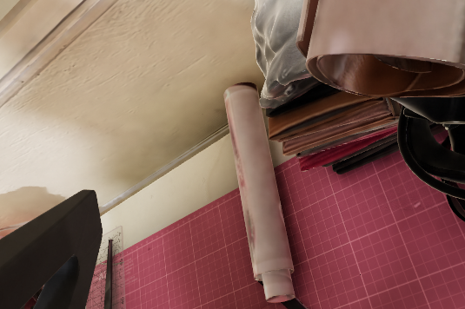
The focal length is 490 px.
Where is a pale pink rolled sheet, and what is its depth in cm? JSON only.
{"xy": [265, 263], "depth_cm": 47.9}
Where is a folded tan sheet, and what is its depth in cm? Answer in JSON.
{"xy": [285, 122], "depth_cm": 43.5}
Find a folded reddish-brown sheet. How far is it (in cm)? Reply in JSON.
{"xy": [385, 107], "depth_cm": 38.6}
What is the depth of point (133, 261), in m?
0.658
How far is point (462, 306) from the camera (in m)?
0.390
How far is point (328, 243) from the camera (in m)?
0.485
